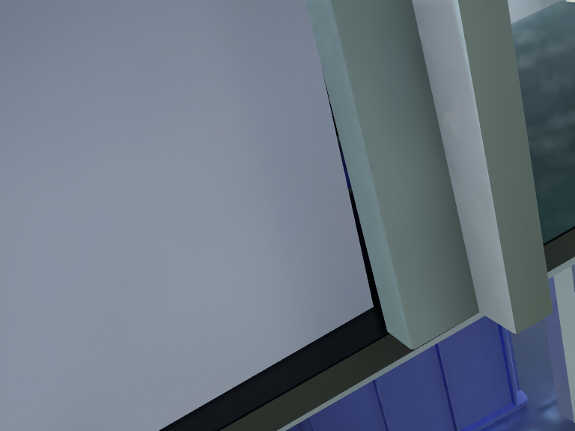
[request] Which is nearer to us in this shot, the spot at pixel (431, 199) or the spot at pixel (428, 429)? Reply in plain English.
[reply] The spot at pixel (431, 199) sits closer.
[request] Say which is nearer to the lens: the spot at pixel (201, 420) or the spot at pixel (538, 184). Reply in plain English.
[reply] The spot at pixel (201, 420) is in front.
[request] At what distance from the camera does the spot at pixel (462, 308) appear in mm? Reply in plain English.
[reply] That's 644mm.
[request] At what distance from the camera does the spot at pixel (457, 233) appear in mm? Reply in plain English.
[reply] Estimated at 618mm.
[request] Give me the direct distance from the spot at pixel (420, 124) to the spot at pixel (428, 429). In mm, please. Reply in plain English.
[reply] I'd say 1052mm.
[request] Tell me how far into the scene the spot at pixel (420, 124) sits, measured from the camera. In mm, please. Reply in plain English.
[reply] Its depth is about 574mm.
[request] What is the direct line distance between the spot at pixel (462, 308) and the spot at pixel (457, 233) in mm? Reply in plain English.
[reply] 65mm
